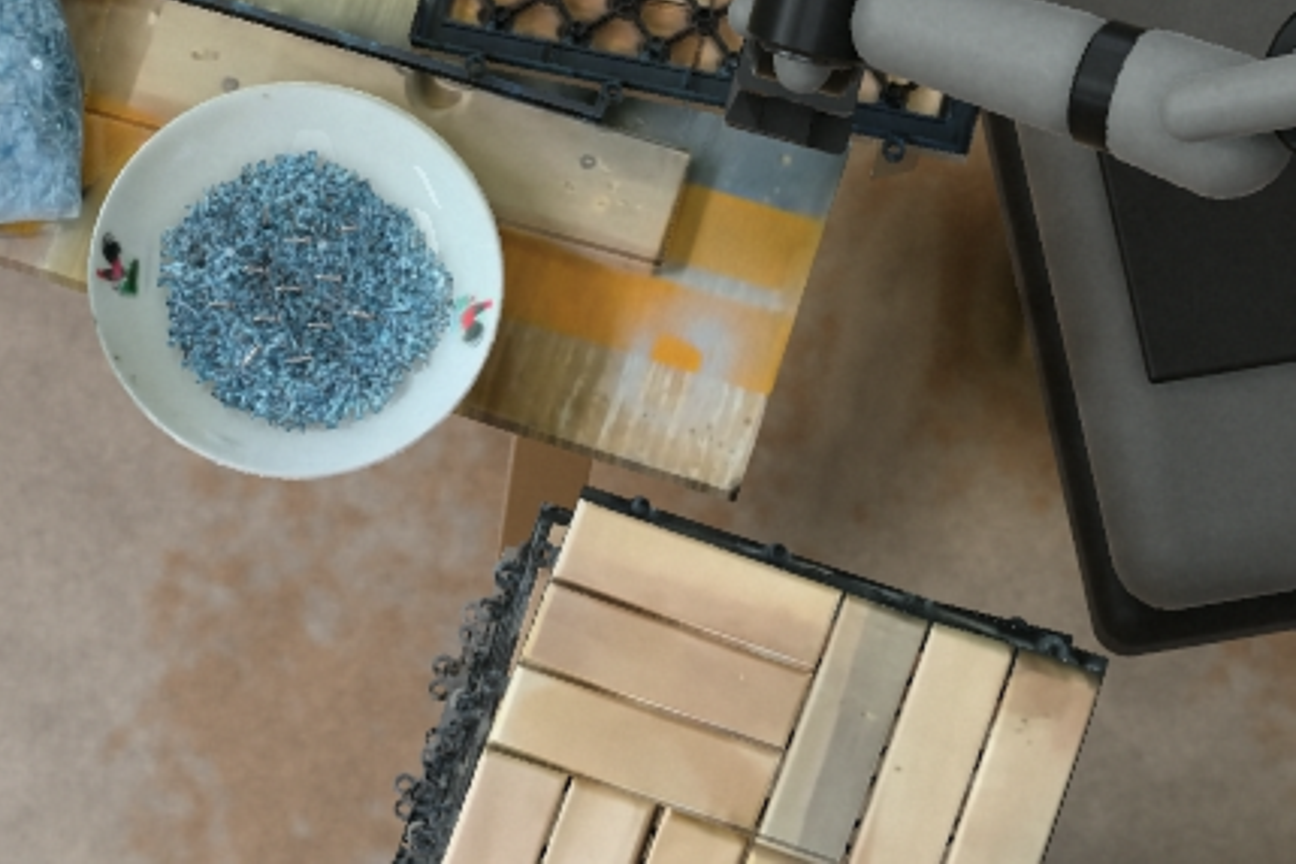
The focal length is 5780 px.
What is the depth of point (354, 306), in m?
3.127
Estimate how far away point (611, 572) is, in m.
3.058
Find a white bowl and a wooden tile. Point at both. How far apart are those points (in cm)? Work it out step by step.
White bowl: pixel (119, 288), depth ≈ 312.0 cm
Wooden tile: pixel (675, 675), depth ≈ 304.1 cm
Difference across the image ≈ 36.2 cm
Depth difference = 312.0 − 304.1 = 7.9 cm
Total distance = √(difference across the image² + depth difference²) = √(36.2² + 7.9²) = 37.1 cm
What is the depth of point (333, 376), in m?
3.118
